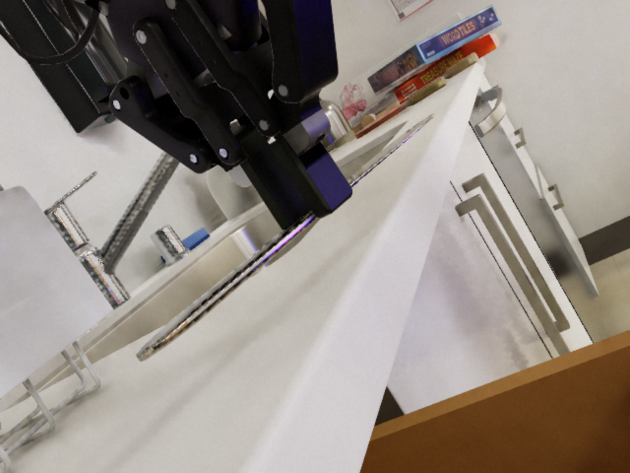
far object the board game box at (x=424, y=56) vs the table knife at (x=199, y=306):
the board game box
the white panel at (x=70, y=298) z distance from camera:
14.9in
pixel (x=223, y=183) depth estimate:
51.6in
the plastic bag at (x=351, y=98) camera range:
78.6in
Euclidean distance the plastic bag at (x=351, y=98) to the white panel at (x=70, y=298):
67.3in
farther object (pixel (x=277, y=82) | pixel (x=524, y=331)):
pixel (x=524, y=331)
